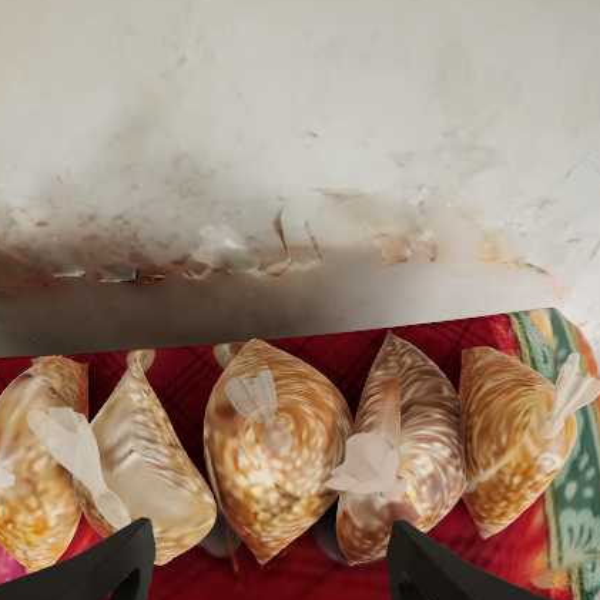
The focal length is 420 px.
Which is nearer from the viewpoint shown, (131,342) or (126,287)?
(126,287)

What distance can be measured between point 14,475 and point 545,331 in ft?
1.160

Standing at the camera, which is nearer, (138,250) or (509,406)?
(509,406)

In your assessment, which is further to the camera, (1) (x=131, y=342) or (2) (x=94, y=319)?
(1) (x=131, y=342)

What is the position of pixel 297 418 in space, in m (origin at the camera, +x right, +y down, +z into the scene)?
(-0.001, 0.056, 0.191)

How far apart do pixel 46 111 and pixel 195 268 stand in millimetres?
225

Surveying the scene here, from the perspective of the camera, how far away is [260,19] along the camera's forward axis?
227 millimetres

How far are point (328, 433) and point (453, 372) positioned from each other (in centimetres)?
11.7

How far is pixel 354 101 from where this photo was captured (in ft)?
0.906

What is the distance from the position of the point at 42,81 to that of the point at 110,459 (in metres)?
0.285

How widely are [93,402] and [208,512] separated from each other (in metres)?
0.135

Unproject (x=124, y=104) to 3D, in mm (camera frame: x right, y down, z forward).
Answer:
(-130, -153, 275)

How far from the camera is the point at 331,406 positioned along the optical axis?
20.5cm

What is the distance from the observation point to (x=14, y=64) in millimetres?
232

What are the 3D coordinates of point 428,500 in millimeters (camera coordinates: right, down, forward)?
(63, 93, 174)

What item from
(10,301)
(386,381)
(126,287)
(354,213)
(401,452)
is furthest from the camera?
(10,301)

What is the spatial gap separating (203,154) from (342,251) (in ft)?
0.537

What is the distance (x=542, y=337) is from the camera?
0.911 ft

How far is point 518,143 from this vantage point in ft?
0.944

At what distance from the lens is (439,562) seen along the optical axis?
0.228ft

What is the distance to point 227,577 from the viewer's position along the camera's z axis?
20.0 cm

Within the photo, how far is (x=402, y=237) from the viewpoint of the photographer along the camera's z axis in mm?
384

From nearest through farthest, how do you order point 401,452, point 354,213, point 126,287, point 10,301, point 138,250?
point 401,452 → point 354,213 → point 138,250 → point 126,287 → point 10,301
